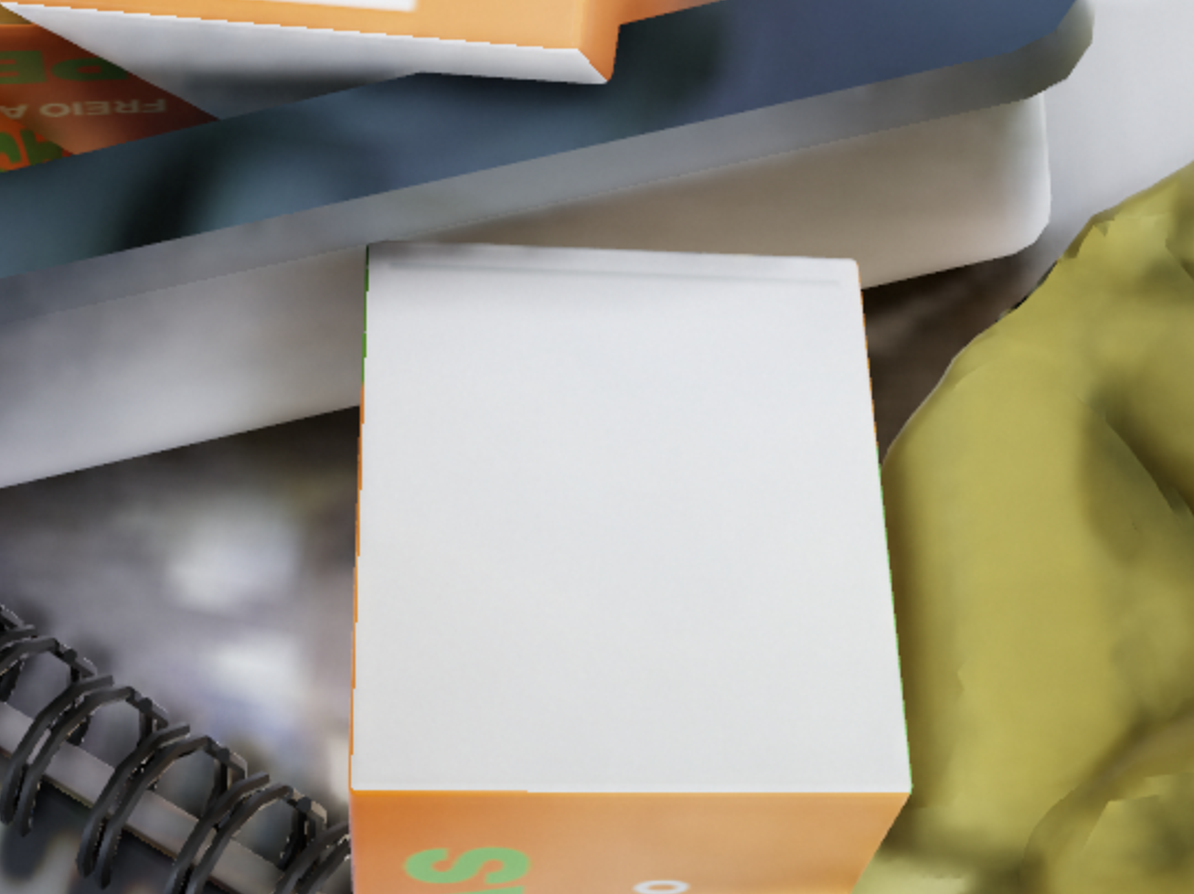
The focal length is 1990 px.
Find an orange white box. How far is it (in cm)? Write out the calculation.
Pixel: (658, 568)
Opposite edges: (350, 683), (900, 683)
Apparent size = 900 - 350 = 550 px
True size ≈ 4.2 cm
Depth = focal length · true size / apparent size = 1990 · 4.2 / 550 = 15.2 cm
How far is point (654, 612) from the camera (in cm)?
15.6
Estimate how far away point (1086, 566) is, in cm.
19.5
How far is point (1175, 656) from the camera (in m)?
0.188
